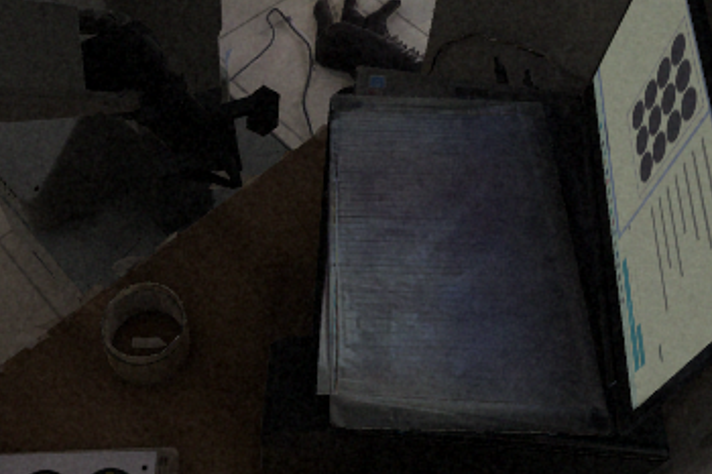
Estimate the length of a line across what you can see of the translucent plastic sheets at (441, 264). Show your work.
Real size ≈ 22.5 cm
Edges: (330, 264), (577, 264)
Size in pixels = 577 − 330 = 247 px
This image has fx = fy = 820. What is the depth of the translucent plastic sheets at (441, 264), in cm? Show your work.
Depth = focal length × real size / size in pixels = 820 × 22.5 / 247 = 74.7 cm
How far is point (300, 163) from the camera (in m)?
1.043
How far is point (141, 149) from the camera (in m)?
1.384
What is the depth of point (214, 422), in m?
0.847
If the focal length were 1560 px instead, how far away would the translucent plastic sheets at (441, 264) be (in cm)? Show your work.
Depth = focal length × real size / size in pixels = 1560 × 22.5 / 247 = 142.1 cm
